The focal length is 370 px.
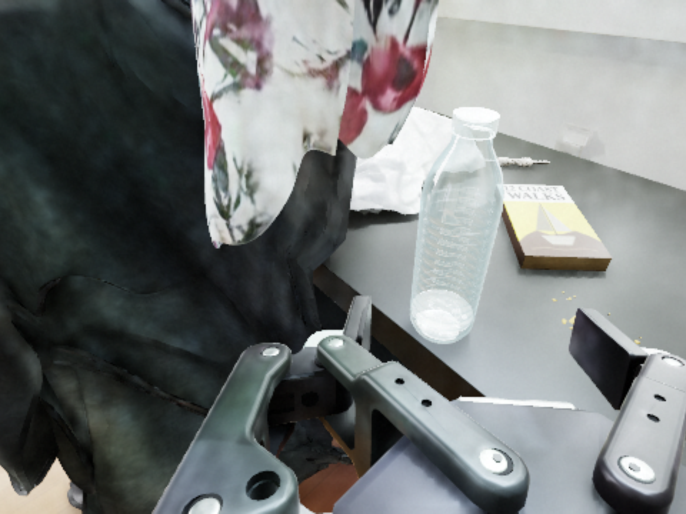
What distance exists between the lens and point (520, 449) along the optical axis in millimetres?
72

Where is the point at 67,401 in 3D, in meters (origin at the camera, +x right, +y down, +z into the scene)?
(-0.356, 0.191, 0.533)

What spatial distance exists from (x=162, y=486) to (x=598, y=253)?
2.249 feet

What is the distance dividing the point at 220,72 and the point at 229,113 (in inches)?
0.75

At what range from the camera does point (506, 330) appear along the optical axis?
335 millimetres

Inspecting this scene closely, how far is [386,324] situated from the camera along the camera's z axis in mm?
367

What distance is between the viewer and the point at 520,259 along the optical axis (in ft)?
1.330

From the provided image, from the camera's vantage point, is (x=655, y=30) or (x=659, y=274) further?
(x=655, y=30)

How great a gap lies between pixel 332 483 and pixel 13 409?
0.466m

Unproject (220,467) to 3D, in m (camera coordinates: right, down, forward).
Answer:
(-0.022, 0.039, 0.072)

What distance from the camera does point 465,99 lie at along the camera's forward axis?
120.6 centimetres

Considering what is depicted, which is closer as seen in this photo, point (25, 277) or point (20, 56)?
point (20, 56)

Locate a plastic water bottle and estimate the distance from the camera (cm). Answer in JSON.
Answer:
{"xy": [462, 174], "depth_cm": 23.0}

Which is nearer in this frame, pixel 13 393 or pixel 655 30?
pixel 13 393

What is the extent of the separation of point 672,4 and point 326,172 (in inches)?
33.69

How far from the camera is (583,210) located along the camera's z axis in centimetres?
50.1

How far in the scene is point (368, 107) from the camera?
254 mm

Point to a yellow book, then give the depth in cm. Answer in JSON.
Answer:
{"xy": [562, 229], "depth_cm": 43.1}

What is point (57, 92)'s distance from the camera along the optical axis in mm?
341
